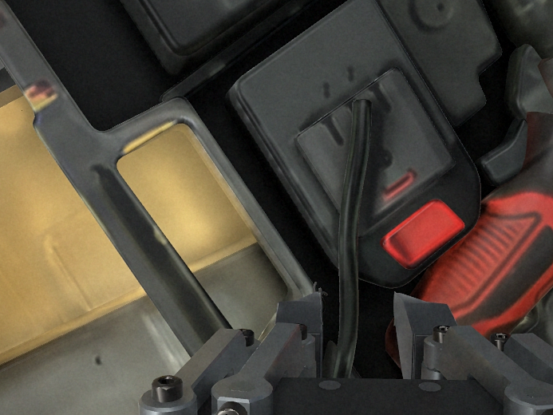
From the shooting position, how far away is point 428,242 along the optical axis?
28.7 cm

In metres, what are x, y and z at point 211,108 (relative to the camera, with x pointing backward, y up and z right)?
(-0.307, 0.044, -0.028)

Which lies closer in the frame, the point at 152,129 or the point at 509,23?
the point at 152,129

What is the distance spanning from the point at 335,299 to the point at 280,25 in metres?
0.125

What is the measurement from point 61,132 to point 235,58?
8.0cm

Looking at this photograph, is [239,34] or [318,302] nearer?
[318,302]

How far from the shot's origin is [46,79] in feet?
0.873

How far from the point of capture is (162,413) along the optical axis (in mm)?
116

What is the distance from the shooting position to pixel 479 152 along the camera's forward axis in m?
0.333

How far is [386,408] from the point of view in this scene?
0.425ft

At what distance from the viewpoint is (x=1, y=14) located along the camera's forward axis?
26.3 centimetres

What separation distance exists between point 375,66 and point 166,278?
4.75 inches

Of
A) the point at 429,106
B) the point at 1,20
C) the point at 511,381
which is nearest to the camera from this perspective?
the point at 511,381

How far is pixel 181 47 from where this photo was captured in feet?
0.852

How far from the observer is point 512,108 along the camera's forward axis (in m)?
0.313

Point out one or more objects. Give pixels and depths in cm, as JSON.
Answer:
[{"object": "black flexible tube", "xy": [346, 335], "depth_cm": 28.2}]

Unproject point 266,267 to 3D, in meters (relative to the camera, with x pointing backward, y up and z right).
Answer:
(-0.322, -0.028, -0.004)

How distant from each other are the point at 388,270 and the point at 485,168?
0.223 feet
